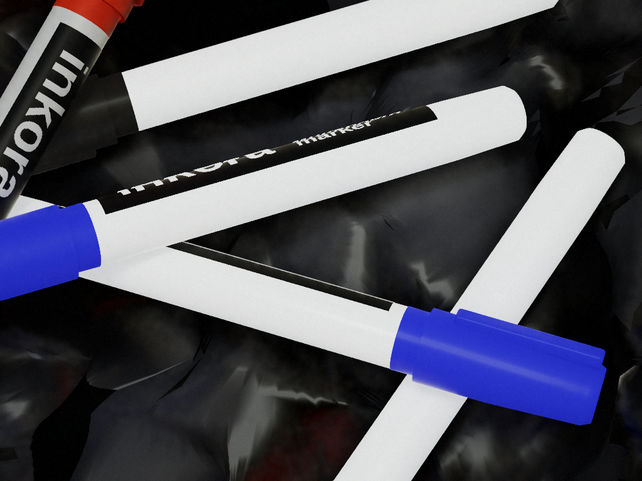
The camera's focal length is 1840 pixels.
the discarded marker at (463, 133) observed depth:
0.384 meters
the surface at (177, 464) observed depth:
0.390 meters
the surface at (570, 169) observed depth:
0.386 meters
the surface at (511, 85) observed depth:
0.412 meters
